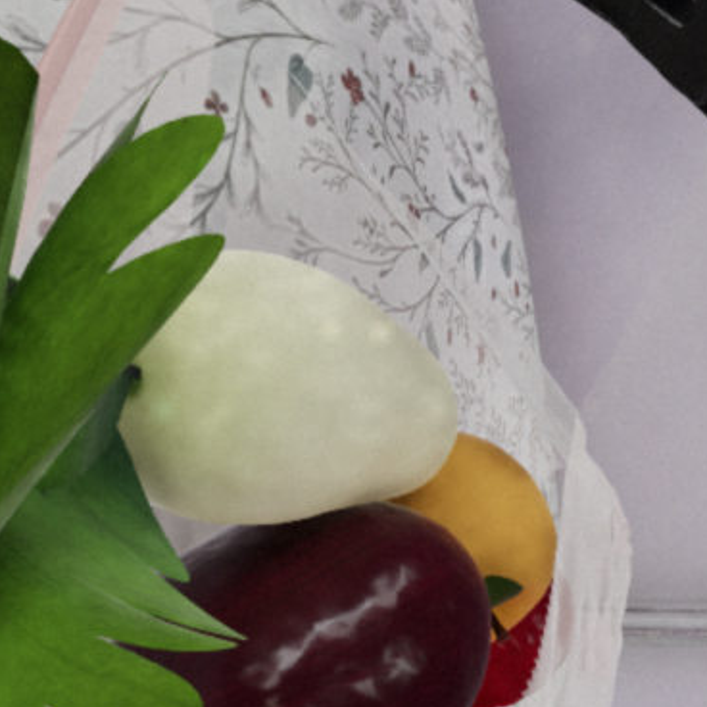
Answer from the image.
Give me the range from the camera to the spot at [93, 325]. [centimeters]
It's about 4.7 cm away.
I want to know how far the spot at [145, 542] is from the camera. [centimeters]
Maybe 7.8 cm.
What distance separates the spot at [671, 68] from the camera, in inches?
About 5.1 in from the camera.
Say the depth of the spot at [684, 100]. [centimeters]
The spot at [684, 100] sits about 52.7 cm away.
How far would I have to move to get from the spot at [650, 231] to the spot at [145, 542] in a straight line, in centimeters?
About 56.4 cm, straight-line.
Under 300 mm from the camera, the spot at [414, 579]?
yes
